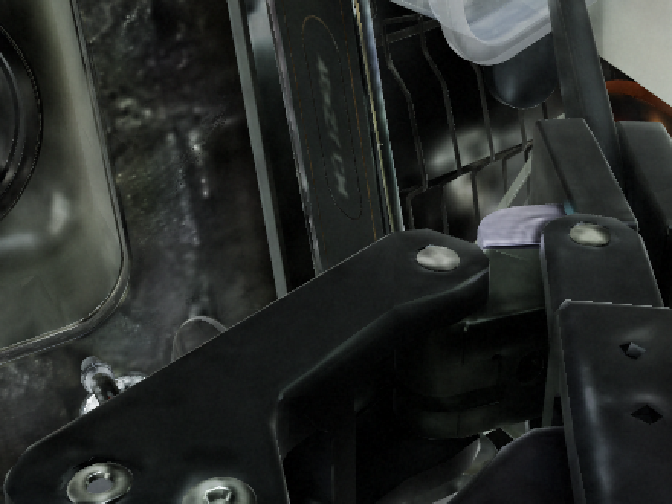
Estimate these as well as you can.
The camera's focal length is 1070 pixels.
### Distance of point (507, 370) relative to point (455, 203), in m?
0.574 m

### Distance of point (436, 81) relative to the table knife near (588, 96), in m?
0.489 m

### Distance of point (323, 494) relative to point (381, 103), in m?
0.355 m

